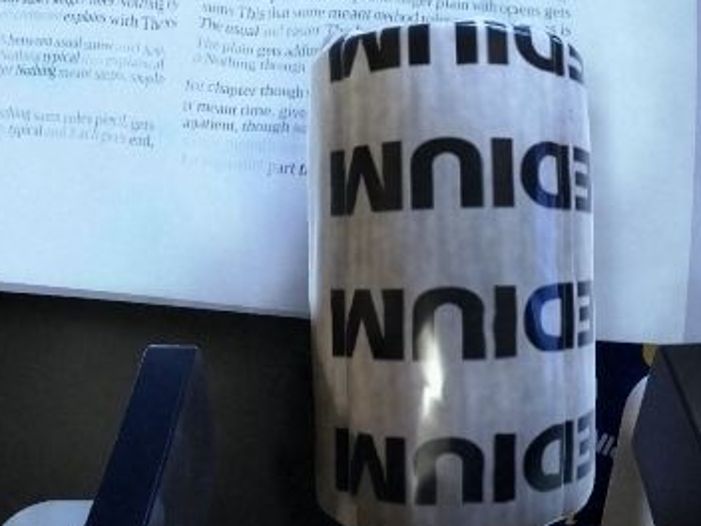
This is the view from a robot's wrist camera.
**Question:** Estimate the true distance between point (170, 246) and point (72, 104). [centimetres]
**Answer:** 4 cm

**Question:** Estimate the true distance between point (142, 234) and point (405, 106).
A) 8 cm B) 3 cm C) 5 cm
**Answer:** A

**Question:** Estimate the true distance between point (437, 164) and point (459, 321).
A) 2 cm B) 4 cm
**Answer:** A

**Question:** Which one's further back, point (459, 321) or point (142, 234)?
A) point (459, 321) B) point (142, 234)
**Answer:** B

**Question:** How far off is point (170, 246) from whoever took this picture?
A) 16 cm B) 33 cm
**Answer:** A

